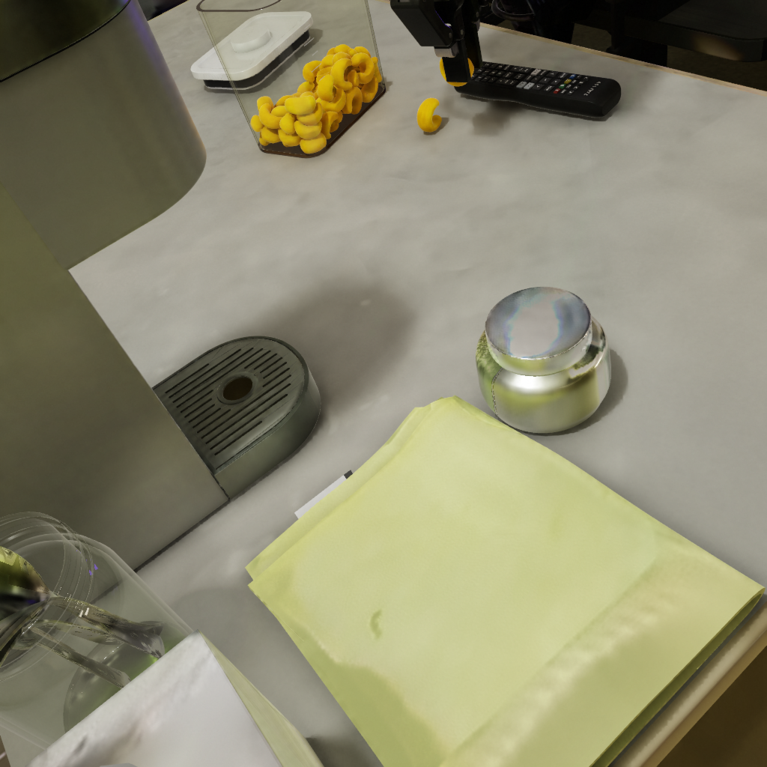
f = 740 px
### Where along the depth axis is the yellow-green cloth at 431,596, counting from the camera, in inches?
14.6 in

### Please check if the silver round jar lid at 523,321's width goes beyond 1 in.
yes

### From the camera's point of view, is the puff at 428,123 or the silver round jar at 572,403 farther away?
the puff

### In this picture, how far from the camera is the black remote control, in inches?
28.8 in

